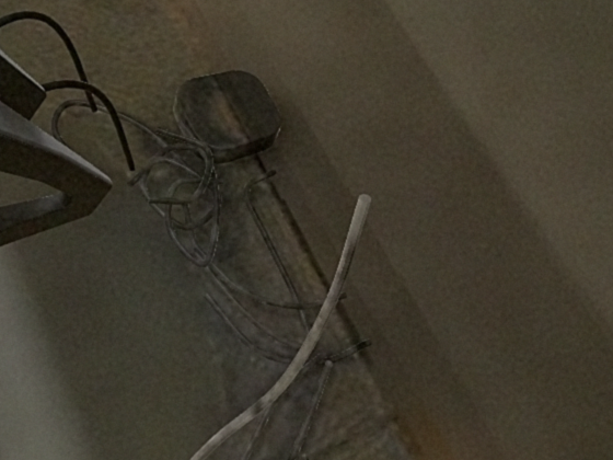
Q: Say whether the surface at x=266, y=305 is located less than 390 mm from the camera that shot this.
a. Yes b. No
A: b.
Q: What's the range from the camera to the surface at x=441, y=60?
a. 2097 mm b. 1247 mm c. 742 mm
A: b.
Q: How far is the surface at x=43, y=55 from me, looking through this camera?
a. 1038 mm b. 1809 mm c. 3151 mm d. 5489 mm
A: a.
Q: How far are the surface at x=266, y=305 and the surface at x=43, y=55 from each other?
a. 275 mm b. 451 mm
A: b.
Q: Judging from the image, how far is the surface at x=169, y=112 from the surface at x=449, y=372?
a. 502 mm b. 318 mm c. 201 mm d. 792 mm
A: a.
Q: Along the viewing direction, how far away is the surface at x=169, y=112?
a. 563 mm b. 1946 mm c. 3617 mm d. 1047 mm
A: d.
